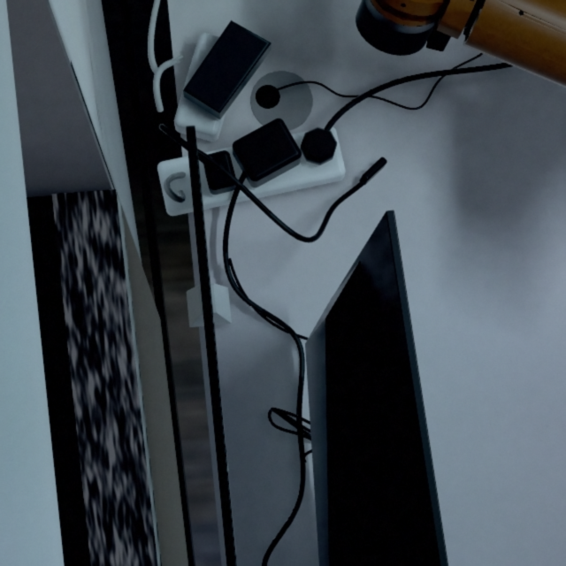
the camera and the spot at 192,148 more than 2 feet apart? Yes or no?
Yes.
the camera and the black power adapter at 220,62 more than 8.7 feet apart? Yes or no?
No.
the camera and the thin black panel at 221,455 more than 3.1 feet apart? Yes or no?
Yes.
the camera and the black monitor at 383,424 more than 3 feet apart? Yes or no?
Yes.
the camera and the thick black cord at 427,74 more than 3 feet apart? Yes or no?
Yes.
the camera and the spot at 238,169 more than 8.8 feet apart? Yes or no?
No.
